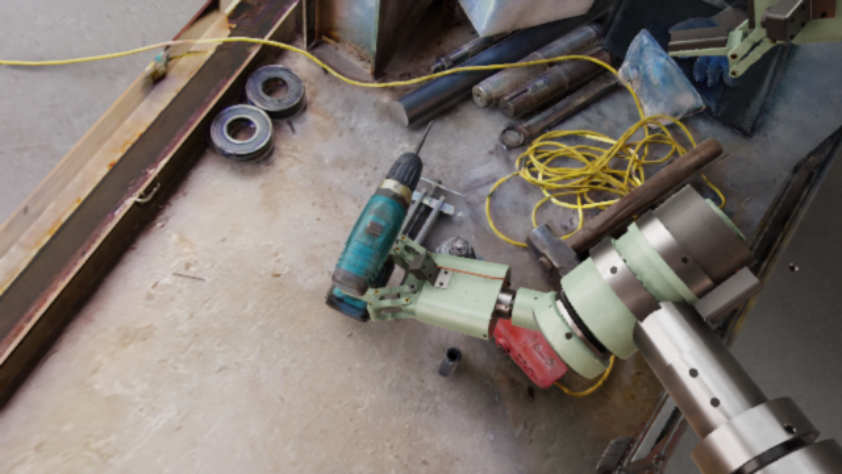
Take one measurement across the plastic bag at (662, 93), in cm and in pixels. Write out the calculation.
Real size ≈ 15.9 cm
Opposite edges: (628, 48), (682, 118)
Size in pixels = √((682 − 628)² + (118 − 48)²) = 88 px
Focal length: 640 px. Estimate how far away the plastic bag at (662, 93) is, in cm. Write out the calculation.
Distance from the camera = focal length × real size ÷ size in pixels = 640 × 15.9 ÷ 88 = 115.6 cm
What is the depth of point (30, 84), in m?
1.07
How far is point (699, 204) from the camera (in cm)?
39.9
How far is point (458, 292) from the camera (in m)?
0.78
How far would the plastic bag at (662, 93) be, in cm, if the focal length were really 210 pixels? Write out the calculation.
Distance from the camera = focal length × real size ÷ size in pixels = 210 × 15.9 ÷ 88 = 37.9 cm
